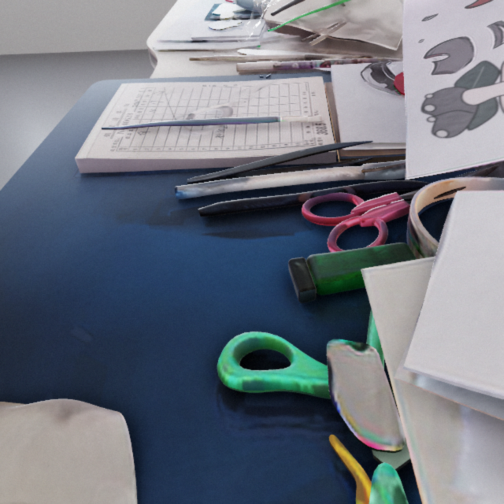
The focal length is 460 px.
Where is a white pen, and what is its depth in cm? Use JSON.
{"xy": [214, 187], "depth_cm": 28.2}
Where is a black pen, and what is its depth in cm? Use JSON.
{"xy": [361, 188], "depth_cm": 27.1}
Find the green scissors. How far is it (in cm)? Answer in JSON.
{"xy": [315, 374], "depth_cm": 18.0}
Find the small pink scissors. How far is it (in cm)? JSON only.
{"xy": [369, 208], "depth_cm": 25.7}
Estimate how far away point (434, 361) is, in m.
0.121
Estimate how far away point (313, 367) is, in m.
0.183
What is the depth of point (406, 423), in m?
0.139
